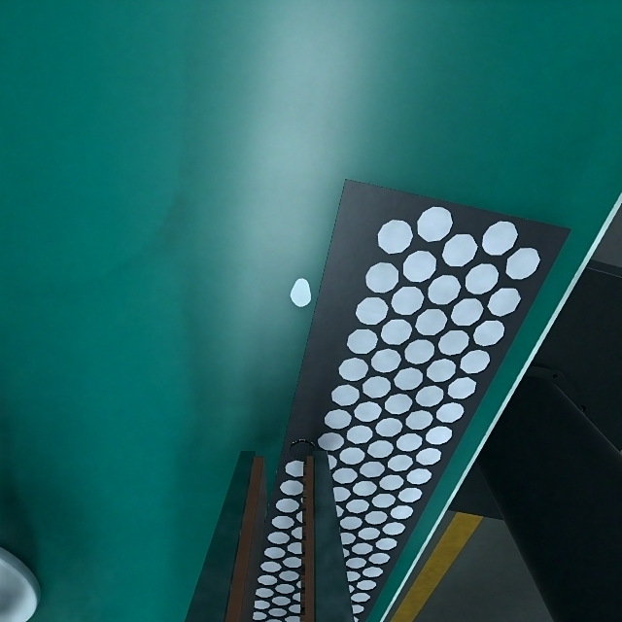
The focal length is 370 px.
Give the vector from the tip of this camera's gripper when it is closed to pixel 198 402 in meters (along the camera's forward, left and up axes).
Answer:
(0.014, 0.032, 0.022)

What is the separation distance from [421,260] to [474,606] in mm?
2029

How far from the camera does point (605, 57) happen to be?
0.283ft

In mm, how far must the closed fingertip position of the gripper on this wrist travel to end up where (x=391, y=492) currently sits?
55

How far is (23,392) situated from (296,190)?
0.392 ft

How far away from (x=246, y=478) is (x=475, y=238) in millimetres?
95

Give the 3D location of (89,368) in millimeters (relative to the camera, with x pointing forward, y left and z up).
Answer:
(126, 76, -20)

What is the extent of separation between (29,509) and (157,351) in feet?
0.351

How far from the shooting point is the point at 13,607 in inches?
7.16

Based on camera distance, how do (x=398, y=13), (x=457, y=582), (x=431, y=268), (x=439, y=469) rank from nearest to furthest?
(x=398, y=13)
(x=431, y=268)
(x=439, y=469)
(x=457, y=582)

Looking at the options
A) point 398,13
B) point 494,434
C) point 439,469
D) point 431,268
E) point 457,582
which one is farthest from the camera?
point 457,582

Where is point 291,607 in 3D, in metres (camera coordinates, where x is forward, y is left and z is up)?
(0.191, 0.010, -0.154)

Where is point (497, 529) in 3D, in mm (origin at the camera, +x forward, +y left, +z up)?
(1320, -668, -783)

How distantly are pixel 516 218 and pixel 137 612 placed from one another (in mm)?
257

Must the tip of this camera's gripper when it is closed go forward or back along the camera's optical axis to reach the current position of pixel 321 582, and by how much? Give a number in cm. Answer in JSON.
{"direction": "back", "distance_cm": 3.6}

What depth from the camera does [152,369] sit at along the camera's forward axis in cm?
12.6

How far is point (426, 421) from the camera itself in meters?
0.134

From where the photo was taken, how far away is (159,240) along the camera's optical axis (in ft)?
0.347

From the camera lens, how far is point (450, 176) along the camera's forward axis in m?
0.098

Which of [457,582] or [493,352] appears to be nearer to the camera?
[493,352]

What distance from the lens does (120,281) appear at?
11.1 centimetres

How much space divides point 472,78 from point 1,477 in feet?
0.705

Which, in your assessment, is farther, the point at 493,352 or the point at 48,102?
the point at 493,352

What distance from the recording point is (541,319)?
11.7 centimetres

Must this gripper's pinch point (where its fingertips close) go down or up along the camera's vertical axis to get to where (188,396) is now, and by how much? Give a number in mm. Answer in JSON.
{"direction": "up", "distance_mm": 25}

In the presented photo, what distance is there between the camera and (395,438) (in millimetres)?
137

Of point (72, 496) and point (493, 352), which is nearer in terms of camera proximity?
point (493, 352)
